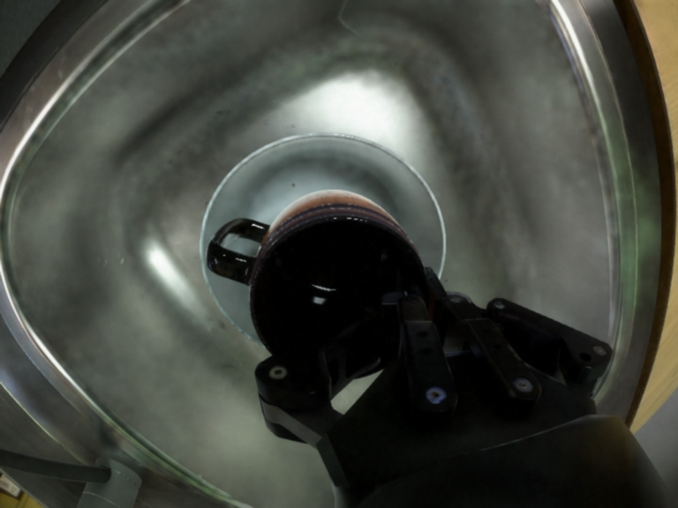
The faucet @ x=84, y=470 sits 12.8 cm from the camera.
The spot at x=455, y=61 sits 19.8 cm from the camera.
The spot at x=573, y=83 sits 11.1 cm from the camera.
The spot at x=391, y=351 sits 12.4 cm from the camera.
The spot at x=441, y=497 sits 3.4 cm from the camera.
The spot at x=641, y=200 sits 13.3 cm from the camera.
